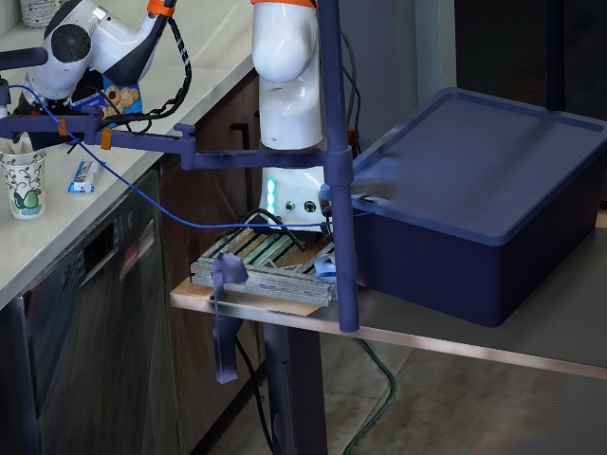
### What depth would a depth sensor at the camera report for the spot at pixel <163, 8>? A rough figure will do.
4.1 metres

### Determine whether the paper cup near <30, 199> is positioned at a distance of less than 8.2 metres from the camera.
Yes

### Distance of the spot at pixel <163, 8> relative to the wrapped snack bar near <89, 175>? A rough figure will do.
0.5 metres

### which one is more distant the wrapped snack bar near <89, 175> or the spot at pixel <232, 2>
The spot at pixel <232, 2>

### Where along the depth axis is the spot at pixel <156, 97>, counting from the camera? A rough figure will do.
4.9 metres

